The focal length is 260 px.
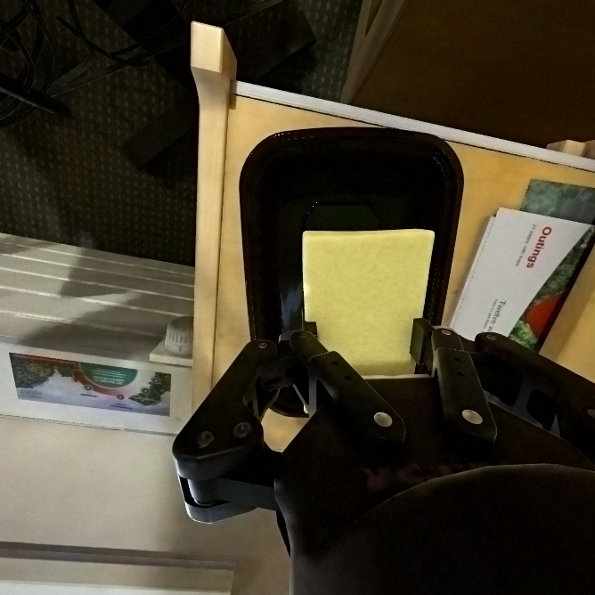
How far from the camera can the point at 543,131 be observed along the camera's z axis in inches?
16.16

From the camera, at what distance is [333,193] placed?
0.201 metres

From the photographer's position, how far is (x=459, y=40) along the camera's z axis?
0.855 feet

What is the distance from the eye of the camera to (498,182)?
0.648 ft

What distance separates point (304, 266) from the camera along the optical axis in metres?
0.131

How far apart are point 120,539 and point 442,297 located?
16.14 inches

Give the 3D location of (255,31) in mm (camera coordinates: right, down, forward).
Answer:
(-113, -745, 696)

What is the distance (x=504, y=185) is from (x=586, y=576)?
0.254 metres

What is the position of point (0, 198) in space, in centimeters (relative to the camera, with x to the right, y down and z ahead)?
(-95.3, -32.8, 87.9)

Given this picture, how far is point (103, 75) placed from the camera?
0.342 metres

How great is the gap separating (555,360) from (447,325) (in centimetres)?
9.3

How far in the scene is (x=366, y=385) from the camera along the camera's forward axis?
0.083m

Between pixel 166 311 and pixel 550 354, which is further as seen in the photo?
pixel 166 311

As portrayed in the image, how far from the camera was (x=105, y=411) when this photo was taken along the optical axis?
1.300 ft

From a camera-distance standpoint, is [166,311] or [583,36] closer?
[583,36]

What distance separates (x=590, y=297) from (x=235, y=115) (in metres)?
0.313

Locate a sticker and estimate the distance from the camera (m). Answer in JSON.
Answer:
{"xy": [77, 379], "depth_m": 0.374}

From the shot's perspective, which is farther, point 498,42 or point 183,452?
point 498,42
